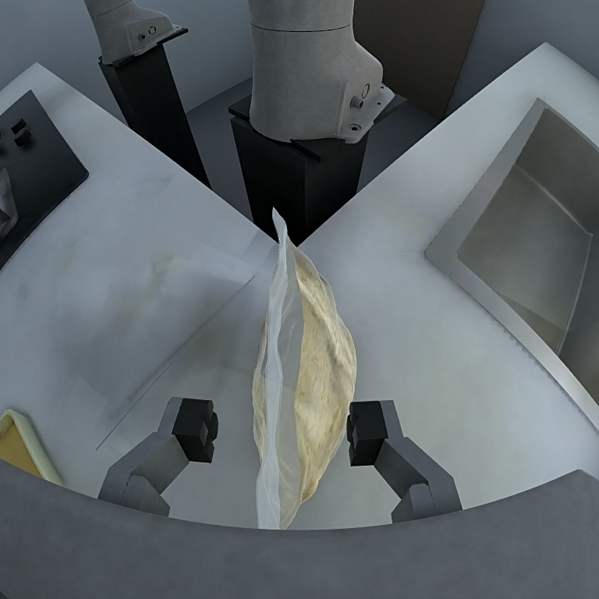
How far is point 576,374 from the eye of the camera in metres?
0.336

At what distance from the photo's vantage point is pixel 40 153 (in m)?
0.364

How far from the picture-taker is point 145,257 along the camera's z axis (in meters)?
0.286

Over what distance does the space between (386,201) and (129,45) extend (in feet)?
2.335

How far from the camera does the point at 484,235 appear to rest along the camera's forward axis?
0.513 meters

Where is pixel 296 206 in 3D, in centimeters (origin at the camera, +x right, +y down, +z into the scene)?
(-0.4, -13.5, 42.8)

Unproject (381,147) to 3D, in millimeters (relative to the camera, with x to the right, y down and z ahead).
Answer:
(425, -795, 1420)

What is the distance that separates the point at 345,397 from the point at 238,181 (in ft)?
4.455

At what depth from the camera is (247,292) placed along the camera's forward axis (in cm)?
27.1

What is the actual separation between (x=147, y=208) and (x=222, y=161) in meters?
1.249

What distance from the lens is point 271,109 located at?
1.005 feet

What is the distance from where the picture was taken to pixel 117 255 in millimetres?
288

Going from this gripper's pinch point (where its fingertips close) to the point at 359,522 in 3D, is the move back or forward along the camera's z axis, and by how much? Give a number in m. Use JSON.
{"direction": "forward", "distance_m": 0.095}

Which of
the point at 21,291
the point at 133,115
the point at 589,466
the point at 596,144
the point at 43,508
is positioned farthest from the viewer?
the point at 133,115

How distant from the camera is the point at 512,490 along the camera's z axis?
0.198 m

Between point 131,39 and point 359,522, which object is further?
point 131,39

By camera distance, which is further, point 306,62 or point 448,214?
point 448,214

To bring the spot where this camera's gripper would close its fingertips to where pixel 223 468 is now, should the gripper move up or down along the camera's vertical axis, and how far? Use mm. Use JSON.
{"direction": "down", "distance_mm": 97}

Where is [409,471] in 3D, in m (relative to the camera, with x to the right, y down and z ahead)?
(0.032, 0.049, 0.074)

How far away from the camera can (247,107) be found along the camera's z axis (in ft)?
1.181

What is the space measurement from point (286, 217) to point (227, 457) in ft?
1.212

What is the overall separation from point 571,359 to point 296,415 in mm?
536

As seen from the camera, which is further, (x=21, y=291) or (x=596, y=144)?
(x=596, y=144)

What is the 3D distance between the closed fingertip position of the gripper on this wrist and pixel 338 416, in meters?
0.061

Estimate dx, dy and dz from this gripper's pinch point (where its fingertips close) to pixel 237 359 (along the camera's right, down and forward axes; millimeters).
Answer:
(-45, 11, 146)

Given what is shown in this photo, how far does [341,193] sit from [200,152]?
4.150ft

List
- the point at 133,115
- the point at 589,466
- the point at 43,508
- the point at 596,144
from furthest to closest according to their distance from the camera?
the point at 133,115 > the point at 596,144 > the point at 589,466 > the point at 43,508
